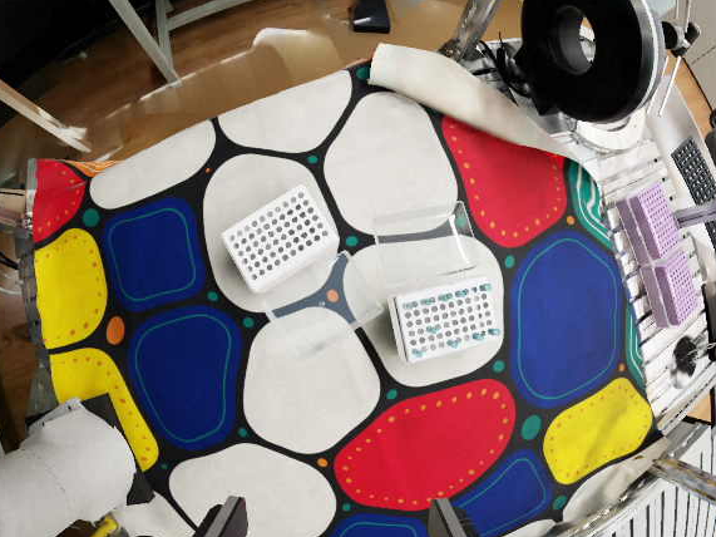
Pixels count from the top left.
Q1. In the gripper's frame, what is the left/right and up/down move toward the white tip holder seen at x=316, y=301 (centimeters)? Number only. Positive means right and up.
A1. (-3.3, 9.4)

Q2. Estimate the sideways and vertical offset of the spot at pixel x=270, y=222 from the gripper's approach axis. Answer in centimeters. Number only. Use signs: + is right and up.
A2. (-8.3, 18.4)

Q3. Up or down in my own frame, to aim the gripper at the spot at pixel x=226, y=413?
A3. down

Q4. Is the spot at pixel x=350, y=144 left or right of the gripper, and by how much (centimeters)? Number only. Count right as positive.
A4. 1.0

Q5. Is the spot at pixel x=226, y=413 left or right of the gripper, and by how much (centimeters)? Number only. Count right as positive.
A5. -15.7

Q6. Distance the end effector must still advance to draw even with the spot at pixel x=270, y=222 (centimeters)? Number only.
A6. 25.0

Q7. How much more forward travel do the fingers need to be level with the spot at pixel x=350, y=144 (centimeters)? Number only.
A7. 31.5

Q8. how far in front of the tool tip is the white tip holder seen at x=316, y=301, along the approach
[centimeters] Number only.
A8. 29.7

